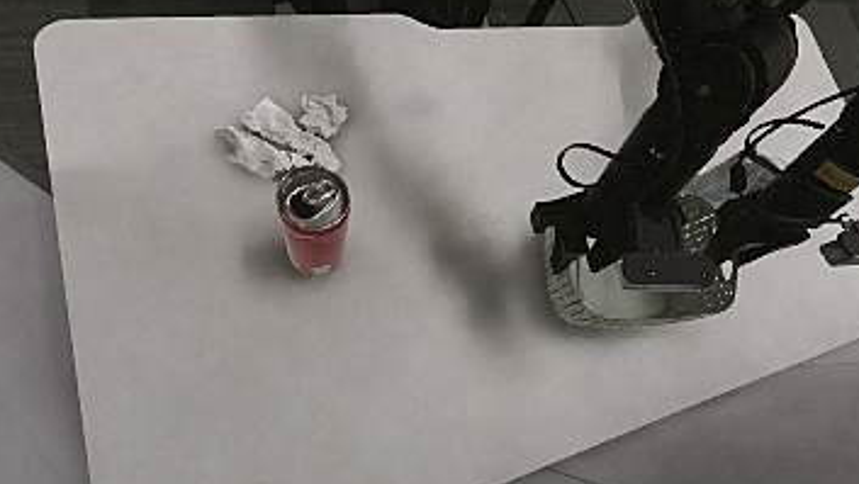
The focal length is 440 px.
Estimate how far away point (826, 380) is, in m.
0.512
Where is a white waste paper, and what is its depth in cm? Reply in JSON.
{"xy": [246, 154], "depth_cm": 46.3}
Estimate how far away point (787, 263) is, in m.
0.681
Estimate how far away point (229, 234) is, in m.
0.460
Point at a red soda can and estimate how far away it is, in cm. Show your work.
Location: (307, 200)
Edge pixels: (280, 221), (347, 221)
Size in pixels = 347 - 280 = 67 px
Real size ≈ 5.1 cm
Distance = focal length × real size / size in pixels = 440 × 5.1 / 67 = 33.5 cm
